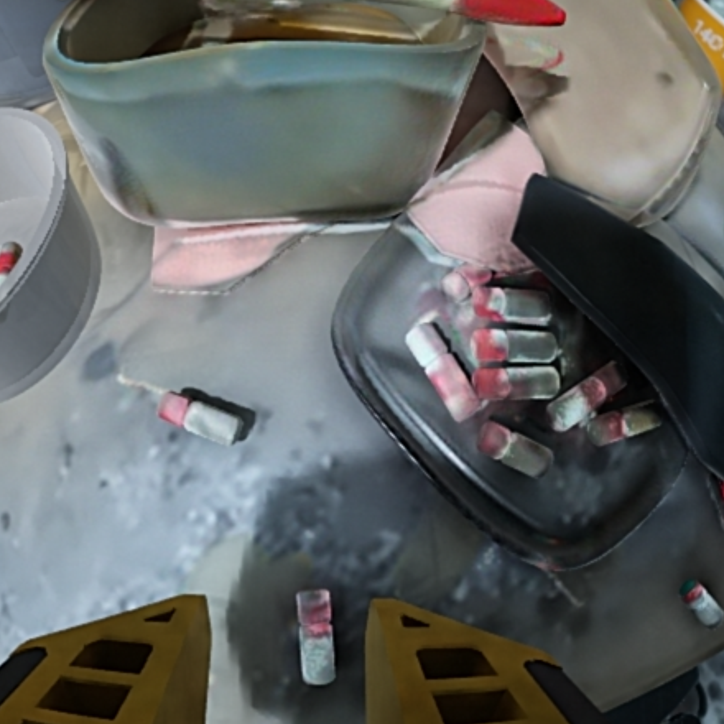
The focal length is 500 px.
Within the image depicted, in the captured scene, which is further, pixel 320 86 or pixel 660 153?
pixel 660 153

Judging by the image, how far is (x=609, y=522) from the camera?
0.12m

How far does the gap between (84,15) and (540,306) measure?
0.15 m

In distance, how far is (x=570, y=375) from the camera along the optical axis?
13.5 centimetres

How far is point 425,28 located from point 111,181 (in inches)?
4.84

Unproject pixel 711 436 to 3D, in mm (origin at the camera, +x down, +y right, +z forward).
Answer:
(16, 104, 124)

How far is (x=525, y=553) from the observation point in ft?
0.38

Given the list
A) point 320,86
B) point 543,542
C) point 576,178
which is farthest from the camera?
point 576,178

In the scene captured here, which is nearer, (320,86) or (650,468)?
(320,86)

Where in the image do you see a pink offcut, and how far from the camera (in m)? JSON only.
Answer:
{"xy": [476, 232], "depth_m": 0.139}

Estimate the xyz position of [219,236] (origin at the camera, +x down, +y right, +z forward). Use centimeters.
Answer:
(-4.1, -4.4, 15.3)

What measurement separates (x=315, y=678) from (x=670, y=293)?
153mm

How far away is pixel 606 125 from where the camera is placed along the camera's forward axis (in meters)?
0.14

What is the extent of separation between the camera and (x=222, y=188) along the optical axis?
129 mm

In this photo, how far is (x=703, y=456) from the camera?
12.4 cm

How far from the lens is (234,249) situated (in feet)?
0.50

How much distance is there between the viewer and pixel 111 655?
0.199 ft
